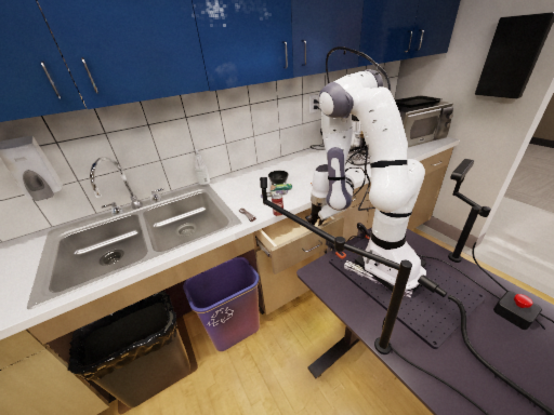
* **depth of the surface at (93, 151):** 1.27 m
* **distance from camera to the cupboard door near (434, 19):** 1.58 m
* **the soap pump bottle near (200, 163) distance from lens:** 1.54 m
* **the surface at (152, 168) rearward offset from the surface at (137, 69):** 0.52 m
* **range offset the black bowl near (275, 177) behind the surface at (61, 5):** 0.79 m
